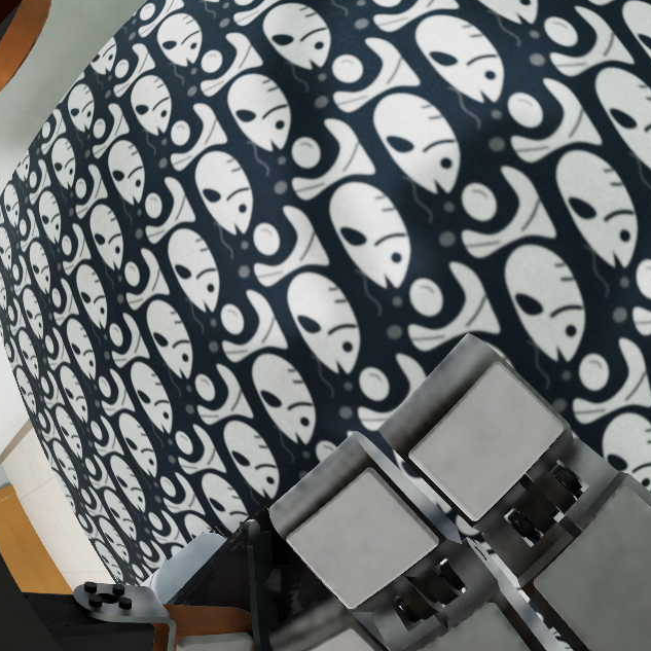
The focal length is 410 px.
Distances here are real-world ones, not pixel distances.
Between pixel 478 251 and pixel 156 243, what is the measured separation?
16.0 cm

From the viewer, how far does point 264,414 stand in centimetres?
19.1

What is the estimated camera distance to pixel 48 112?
13.89 inches

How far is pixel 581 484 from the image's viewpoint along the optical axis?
76 mm

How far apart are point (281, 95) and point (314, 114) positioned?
21 mm

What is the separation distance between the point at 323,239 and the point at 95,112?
0.619ft

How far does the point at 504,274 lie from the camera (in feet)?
0.461

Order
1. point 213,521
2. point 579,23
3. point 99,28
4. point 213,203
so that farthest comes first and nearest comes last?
point 99,28 → point 213,521 → point 213,203 → point 579,23

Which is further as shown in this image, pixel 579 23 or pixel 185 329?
pixel 185 329

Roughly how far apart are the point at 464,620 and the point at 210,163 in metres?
0.202

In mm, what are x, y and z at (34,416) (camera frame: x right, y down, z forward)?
(-265, 79, 297)

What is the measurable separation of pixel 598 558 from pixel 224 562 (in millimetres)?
120

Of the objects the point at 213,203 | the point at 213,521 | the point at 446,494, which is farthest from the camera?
the point at 213,521

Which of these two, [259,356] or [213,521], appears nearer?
[259,356]

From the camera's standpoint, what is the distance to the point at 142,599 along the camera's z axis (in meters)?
0.088

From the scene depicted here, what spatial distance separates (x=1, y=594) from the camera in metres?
0.010

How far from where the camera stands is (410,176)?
148mm

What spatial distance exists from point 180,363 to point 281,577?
127 millimetres

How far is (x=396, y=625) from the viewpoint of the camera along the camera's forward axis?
3.06 inches

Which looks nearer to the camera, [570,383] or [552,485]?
[552,485]

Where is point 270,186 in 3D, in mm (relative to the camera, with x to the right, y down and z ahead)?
(-24, -62, 172)

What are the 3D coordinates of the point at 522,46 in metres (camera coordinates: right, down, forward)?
(0.078, -0.111, 0.121)

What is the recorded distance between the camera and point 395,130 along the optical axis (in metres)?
0.147
